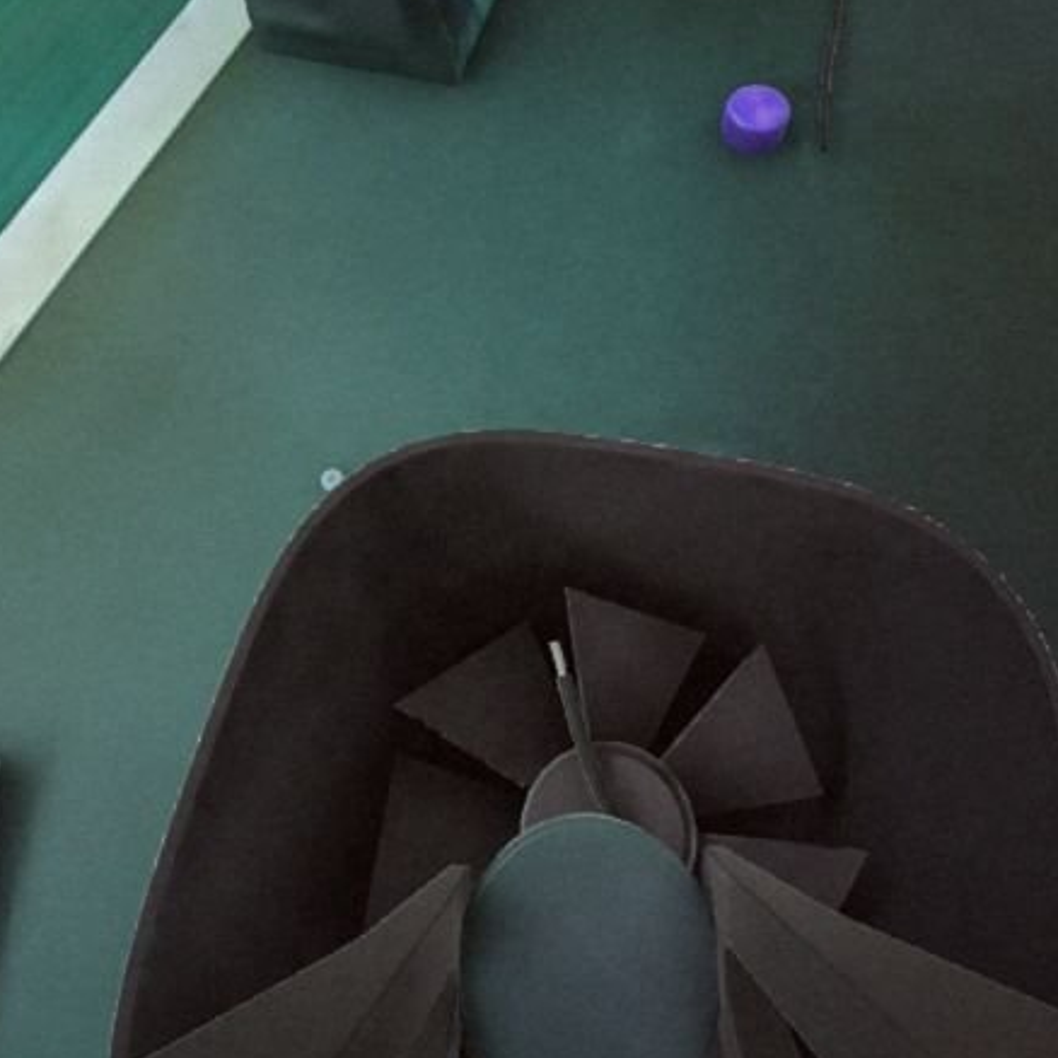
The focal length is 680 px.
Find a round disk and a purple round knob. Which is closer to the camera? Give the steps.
Round disk: pixel (571, 911), depth ≈ 9.8 cm
Purple round knob: pixel (750, 114), depth ≈ 28.2 cm
Depths: 9.8 < 28.2
Closer to the camera: round disk
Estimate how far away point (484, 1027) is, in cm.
9.3
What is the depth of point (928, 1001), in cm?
5.3
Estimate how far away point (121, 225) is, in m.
0.281
